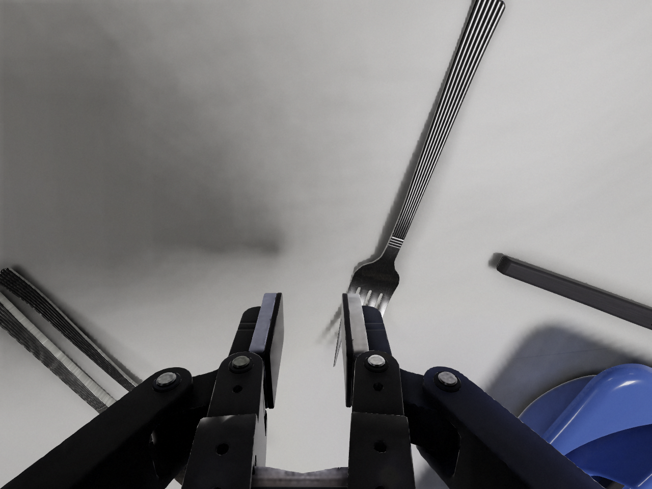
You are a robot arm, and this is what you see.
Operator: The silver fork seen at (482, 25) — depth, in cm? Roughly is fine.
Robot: ~16 centimetres
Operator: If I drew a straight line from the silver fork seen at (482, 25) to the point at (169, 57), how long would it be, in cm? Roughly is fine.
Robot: ~14 centimetres
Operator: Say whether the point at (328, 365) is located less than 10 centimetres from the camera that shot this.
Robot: no
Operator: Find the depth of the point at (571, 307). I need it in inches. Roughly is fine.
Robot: ~9 inches
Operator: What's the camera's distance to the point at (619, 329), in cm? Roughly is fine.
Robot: ~23 centimetres
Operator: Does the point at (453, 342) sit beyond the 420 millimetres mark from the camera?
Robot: no
